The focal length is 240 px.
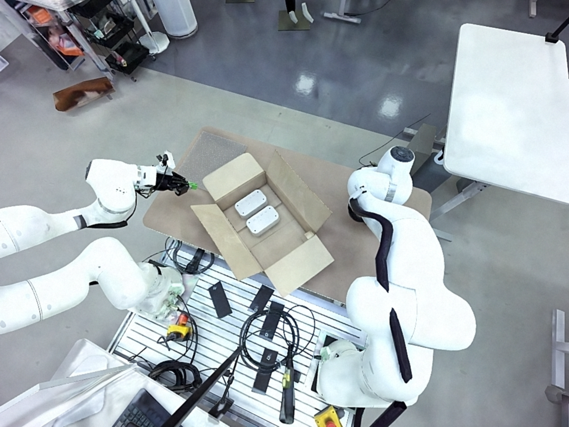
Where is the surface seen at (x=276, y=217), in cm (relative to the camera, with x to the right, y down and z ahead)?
(-3.2, 1.5, 102.2)

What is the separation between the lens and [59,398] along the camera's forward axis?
65.1 cm

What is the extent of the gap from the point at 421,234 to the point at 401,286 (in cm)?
10.6

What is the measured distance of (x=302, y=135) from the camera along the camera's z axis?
233.1 cm

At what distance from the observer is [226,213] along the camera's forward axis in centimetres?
108.3

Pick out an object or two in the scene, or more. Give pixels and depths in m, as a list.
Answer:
- small white clock (263, 218): 1.022 m
- open brown cardboard box (268, 252): 1.014 m
- stop switch (179, 332): 0.969 m

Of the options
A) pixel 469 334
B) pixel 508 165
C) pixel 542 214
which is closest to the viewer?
pixel 469 334

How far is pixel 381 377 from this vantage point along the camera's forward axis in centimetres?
43.9

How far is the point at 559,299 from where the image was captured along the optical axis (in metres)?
1.731

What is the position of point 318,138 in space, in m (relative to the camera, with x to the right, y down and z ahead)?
(0.320, -0.711, 2.310)

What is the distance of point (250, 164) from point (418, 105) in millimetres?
2196

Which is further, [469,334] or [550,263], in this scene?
[550,263]

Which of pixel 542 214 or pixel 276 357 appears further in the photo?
pixel 542 214

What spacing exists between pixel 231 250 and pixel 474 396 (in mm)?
1863

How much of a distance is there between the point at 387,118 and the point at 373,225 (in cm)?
217.4

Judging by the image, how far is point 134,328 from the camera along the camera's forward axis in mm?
1051

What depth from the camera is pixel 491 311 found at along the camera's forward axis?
67.63 inches

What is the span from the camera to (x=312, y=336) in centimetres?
101.8
